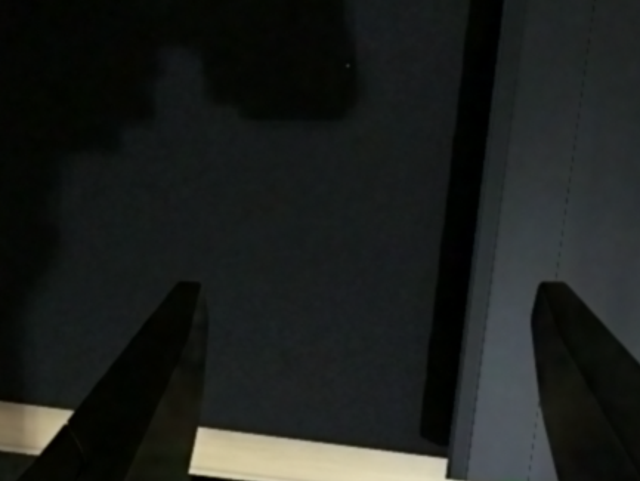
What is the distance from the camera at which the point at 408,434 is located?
354mm

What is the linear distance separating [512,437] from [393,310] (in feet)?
0.233

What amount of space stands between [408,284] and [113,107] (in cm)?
14.5

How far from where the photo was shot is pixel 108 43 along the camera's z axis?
34.1 centimetres

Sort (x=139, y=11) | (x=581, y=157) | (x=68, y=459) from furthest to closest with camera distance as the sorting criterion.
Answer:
(x=139, y=11) → (x=581, y=157) → (x=68, y=459)

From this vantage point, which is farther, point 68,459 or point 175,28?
point 175,28

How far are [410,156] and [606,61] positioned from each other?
0.085m

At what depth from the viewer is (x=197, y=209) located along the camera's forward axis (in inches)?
13.67

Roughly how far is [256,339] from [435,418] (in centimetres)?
8.5

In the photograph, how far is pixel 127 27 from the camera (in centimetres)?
34.0

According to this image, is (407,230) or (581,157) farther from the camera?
(407,230)

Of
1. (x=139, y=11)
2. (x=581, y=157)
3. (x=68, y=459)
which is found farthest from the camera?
(x=139, y=11)

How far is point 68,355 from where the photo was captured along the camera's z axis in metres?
0.355

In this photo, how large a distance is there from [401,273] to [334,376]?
5.3cm

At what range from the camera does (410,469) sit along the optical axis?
14.17 inches

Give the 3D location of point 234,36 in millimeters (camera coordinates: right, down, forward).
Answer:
(-35, -84, 340)

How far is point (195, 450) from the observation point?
14.24 inches

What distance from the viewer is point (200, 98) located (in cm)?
34.3

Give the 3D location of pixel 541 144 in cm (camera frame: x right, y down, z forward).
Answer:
(8.5, -3.7, 31.4)

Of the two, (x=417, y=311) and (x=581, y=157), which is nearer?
(x=581, y=157)

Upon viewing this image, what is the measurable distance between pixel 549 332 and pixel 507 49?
207 millimetres

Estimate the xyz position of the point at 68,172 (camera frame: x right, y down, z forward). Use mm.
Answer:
(-106, -29, 347)

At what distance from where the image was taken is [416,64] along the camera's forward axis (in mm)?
339
